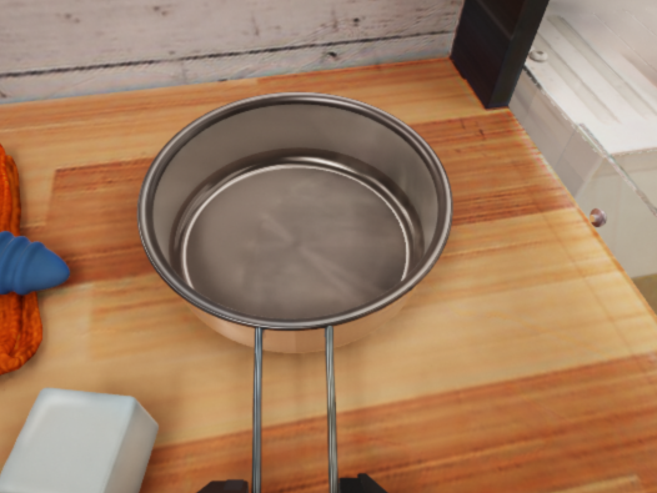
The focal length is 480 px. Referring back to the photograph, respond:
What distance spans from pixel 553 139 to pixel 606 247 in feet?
0.168

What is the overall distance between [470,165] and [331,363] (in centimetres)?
12.3

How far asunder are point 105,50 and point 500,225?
0.185 m

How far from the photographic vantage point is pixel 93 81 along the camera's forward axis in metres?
0.221

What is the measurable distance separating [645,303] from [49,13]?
0.251 m

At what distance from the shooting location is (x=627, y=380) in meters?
0.147

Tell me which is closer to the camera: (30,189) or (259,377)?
(259,377)

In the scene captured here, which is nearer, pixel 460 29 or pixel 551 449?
pixel 551 449

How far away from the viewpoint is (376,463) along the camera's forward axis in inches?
5.09

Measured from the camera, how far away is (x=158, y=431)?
13.2 centimetres

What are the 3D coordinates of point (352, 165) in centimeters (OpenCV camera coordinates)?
(1.0, -3.3, 19.4)

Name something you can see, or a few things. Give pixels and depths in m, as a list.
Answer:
- silver metal pan [249,219]: 0.179 m
- light grey cube [79,474]: 0.103 m

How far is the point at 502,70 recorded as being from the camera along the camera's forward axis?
0.692 feet

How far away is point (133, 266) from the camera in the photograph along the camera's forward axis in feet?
0.545

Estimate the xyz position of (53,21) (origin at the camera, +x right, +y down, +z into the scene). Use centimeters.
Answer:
(-11.5, -9.4, 19.7)

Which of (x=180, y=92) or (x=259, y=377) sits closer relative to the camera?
(x=259, y=377)

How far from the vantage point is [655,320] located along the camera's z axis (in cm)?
16.0

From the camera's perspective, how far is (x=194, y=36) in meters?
0.215
